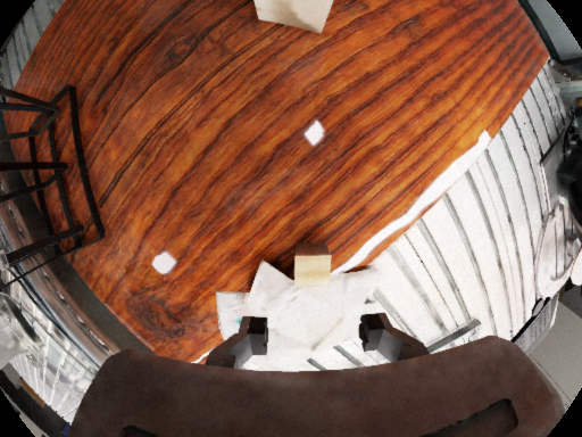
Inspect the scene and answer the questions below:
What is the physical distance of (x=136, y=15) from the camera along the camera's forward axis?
145 mm

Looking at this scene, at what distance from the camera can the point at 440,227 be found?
0.689ft

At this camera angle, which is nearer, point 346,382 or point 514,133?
point 346,382

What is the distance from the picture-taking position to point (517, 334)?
281mm

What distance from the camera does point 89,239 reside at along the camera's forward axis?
0.213 metres

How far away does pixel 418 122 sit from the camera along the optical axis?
18.2 cm

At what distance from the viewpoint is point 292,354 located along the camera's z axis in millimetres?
237

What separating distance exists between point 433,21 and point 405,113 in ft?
0.420

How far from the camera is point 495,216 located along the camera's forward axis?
207 millimetres

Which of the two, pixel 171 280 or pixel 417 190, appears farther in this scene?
pixel 171 280

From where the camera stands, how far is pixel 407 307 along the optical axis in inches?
9.30

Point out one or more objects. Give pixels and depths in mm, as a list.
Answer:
- black cup rack (52,241): 139 mm
- small wooden block (310,256): 185 mm

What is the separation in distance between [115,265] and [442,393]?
31.7 cm

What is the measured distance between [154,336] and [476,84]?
1.638 feet

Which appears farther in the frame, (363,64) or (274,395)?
(363,64)

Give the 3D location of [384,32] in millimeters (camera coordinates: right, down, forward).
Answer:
(90, -178, 159)

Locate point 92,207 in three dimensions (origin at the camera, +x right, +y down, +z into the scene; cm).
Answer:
(-22.0, -1.2, 19.1)
